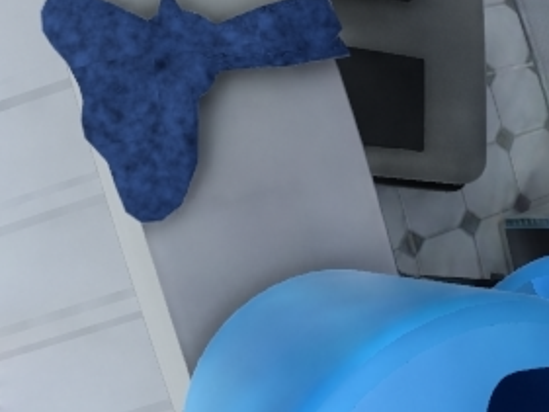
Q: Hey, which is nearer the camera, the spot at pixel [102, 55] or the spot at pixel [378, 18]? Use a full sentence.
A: Depth-wise, of the spot at pixel [102, 55] and the spot at pixel [378, 18], the nearer is the spot at pixel [102, 55].
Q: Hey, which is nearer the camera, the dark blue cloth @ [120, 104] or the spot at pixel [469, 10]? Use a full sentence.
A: Depth-wise, of the dark blue cloth @ [120, 104] and the spot at pixel [469, 10], the nearer is the dark blue cloth @ [120, 104].
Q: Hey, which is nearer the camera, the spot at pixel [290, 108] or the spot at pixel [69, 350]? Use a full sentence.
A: Depth-wise, of the spot at pixel [290, 108] and the spot at pixel [69, 350], the nearer is the spot at pixel [290, 108].
